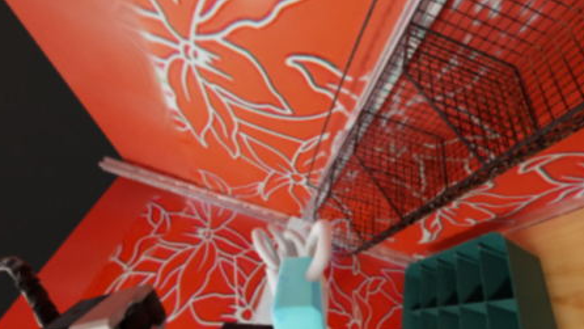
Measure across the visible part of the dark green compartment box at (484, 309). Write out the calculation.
Actual span ~ 30.3 cm
Edge pixels: (403, 306), (553, 313)
Apparent span = sqrt((553 - 403)**2 + (313 - 306)**2) = 150 px
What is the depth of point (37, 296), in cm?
15.2
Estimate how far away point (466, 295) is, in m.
0.476
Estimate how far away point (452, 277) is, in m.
0.557
